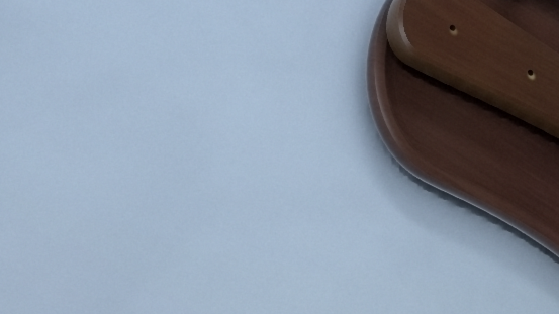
Work out how far the brown wooden board located at (481, 67) is from the camera's viewpoint.
812 millimetres
What distance is pixel (173, 276) from the camera at?
763 millimetres
distance the brown wooden board located at (481, 67) and pixel (256, 54)
111 millimetres
